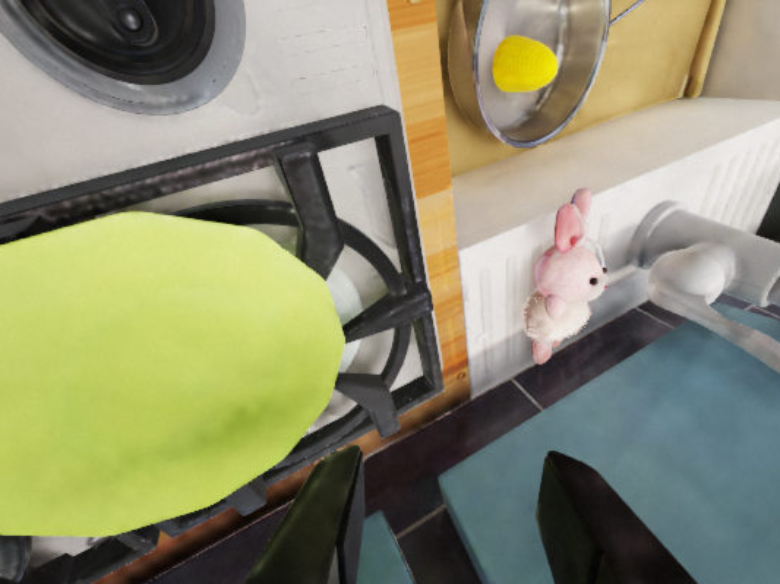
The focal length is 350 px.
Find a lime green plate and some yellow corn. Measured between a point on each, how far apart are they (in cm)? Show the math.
Lime green plate: at (227, 362), depth ≈ 10.7 cm
Yellow corn: at (530, 60), depth ≈ 20.9 cm
Gap in the image plane ≈ 20.2 cm
Depth gap = 20.9 - 10.7 = 10.2 cm
Distance = √(gap in the image plane² + depth gap²) = √(20.2² + 10.2²) = 22.6 cm
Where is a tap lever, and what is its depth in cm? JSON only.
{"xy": [672, 277], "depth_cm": 19.6}
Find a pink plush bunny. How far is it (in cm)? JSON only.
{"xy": [559, 311], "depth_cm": 18.3}
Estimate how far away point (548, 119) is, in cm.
25.0
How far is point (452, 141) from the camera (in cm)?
24.7
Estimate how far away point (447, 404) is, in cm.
23.3
